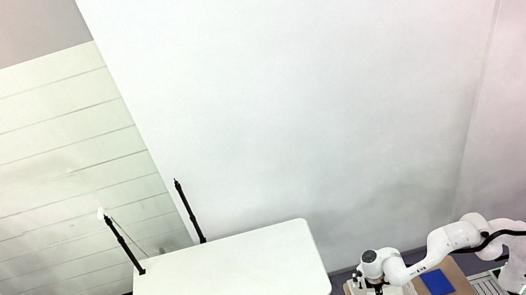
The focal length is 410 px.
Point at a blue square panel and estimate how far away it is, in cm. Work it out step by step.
Pixel: (437, 278)
Endpoints: (429, 271), (445, 294)
Apparent span = √((445 - 429)² + (294 - 271)²) = 28 px
Physical span ≈ 13.7 cm
Distance = focal length × physical span / apparent span = 410 × 13.7 / 28 = 200.6 cm
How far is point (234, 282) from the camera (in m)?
2.414
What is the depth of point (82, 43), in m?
2.105
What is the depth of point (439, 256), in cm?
177.3
